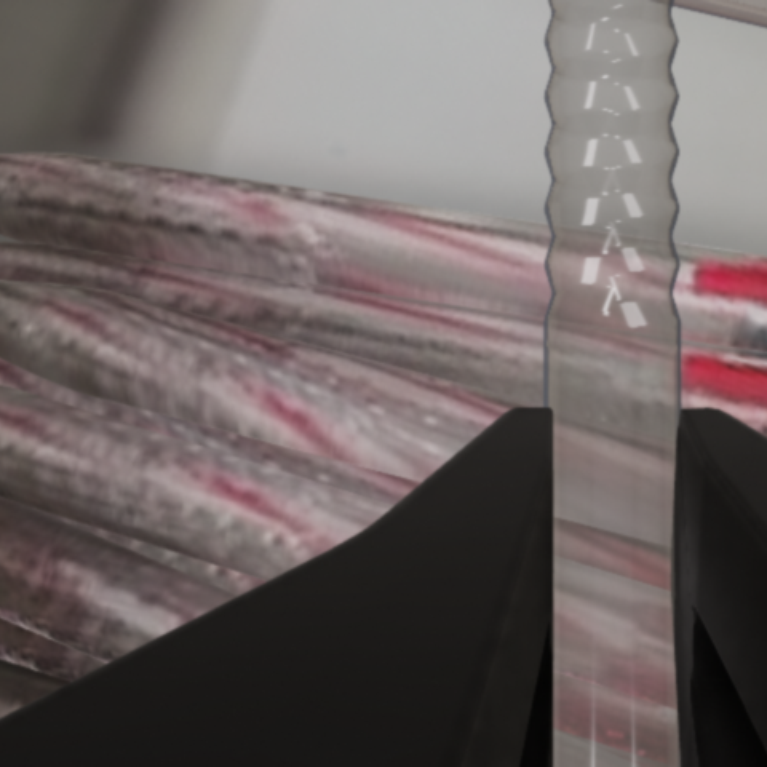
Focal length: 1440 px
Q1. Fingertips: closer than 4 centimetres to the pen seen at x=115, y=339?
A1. No

